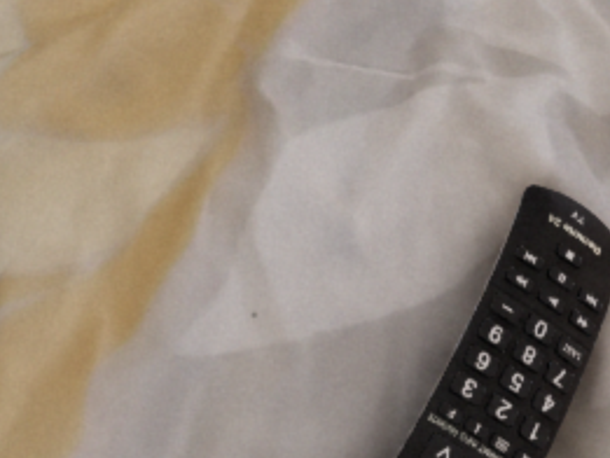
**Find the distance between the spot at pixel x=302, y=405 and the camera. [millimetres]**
209mm

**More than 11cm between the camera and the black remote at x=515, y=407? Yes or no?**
yes

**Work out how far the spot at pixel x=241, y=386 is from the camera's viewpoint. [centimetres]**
20.3cm

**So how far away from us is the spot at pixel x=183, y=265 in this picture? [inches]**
8.2in

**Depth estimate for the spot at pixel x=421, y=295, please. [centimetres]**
23.3cm

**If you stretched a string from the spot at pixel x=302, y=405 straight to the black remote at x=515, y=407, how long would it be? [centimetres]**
7.5cm

